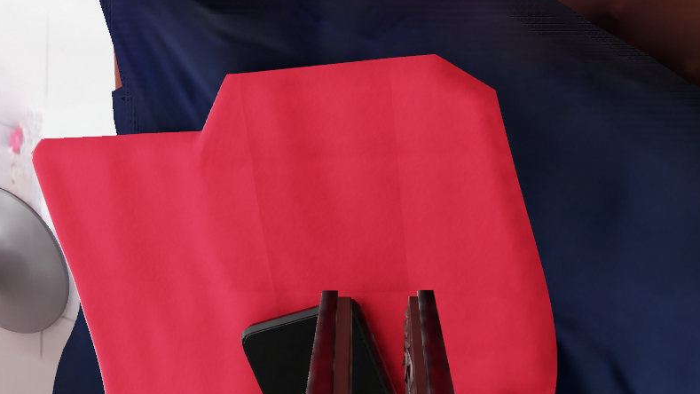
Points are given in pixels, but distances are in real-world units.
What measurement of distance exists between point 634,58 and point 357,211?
156mm

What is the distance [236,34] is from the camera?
282 mm

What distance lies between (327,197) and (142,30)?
0.358 feet

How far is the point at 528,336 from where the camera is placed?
280 mm

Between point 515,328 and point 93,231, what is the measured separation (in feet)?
0.74

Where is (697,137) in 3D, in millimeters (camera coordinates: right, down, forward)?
(164, -28, 290)

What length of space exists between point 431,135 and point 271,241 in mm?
95

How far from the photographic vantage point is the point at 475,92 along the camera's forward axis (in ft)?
0.83

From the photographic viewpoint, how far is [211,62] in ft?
0.92

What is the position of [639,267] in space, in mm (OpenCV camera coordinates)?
(135, 33, 284)

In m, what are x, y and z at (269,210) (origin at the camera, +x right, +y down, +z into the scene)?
(-0.038, 0.007, 0.294)

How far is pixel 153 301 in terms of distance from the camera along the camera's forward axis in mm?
343

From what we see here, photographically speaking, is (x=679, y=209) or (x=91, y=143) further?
(x=91, y=143)

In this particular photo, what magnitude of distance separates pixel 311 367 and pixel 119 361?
0.29 meters

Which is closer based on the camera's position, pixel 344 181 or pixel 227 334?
pixel 344 181

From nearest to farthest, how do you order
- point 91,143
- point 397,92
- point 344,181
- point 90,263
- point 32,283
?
point 397,92, point 344,181, point 91,143, point 90,263, point 32,283

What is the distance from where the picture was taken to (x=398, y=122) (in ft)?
0.88

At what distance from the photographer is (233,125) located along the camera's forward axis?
28.5 cm

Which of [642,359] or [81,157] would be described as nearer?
[642,359]

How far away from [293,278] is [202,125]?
0.09 m

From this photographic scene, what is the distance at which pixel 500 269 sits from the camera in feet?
0.91

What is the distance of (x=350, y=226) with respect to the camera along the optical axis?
29.0 centimetres

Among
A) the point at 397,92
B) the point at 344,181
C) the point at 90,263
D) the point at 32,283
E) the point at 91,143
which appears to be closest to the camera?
the point at 397,92
